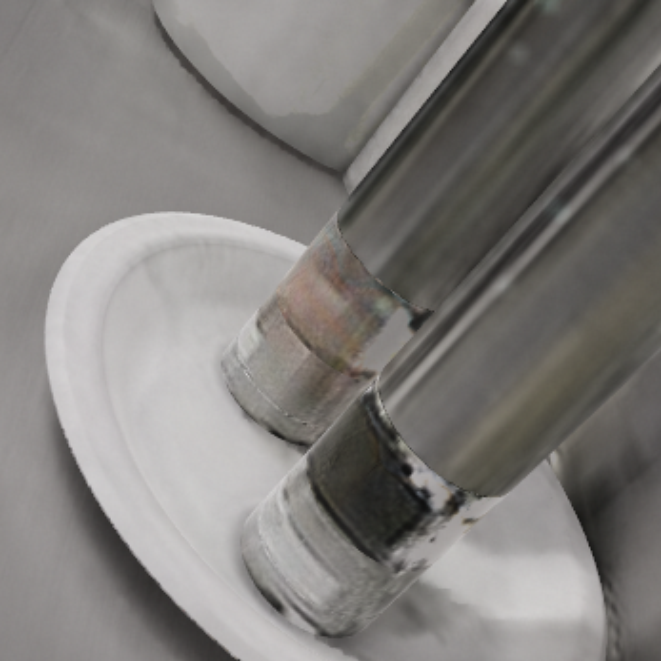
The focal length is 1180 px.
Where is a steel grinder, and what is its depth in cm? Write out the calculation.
Pixel: (393, 522)
Endpoints: (299, 459), (416, 580)
Apparent size = sqrt((416 - 299)^2 + (580 - 459)^2) = 168 px
True size: about 5.0 cm
Distance from the camera = focal length * true size / apparent size = 1180 * 5.0 / 168 = 35.1 cm
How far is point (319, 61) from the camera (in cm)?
55.5
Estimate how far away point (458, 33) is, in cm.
55.5
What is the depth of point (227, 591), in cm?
31.5
